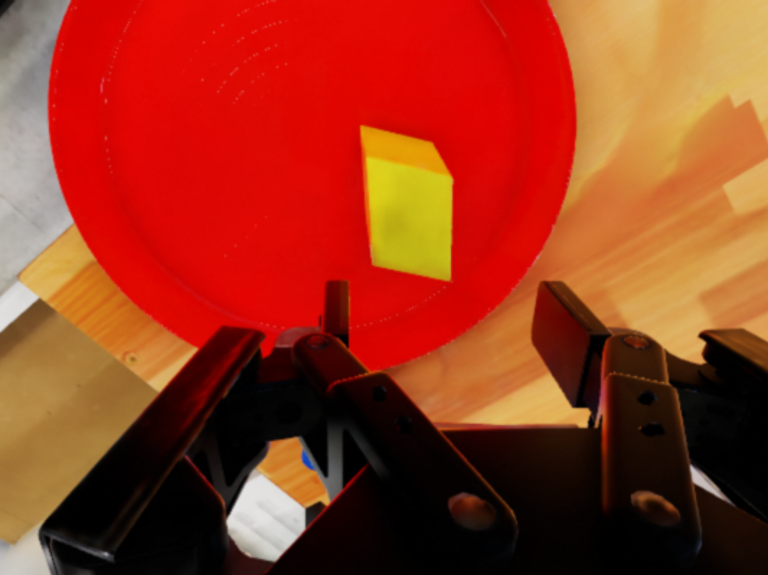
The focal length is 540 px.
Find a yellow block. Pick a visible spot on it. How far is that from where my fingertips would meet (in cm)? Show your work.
Where the fingertips would meet: pixel (438, 301), depth ≈ 17.3 cm
Yellow block: pixel (401, 205), depth ≈ 17.5 cm
Forward = object depth − fingertip depth = 17.5 − 17.3 = 0.2 cm
Right of the fingertips ≈ -1.2 cm
Down from the fingertips ≈ -3.1 cm
Straight-line distance = √(forward² + right² + down²) = √(0.2² + (-1.2)² + (-3.1)²) = 3.3 cm
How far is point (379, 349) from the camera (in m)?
0.239
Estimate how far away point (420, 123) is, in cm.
20.0
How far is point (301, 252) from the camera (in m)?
0.228
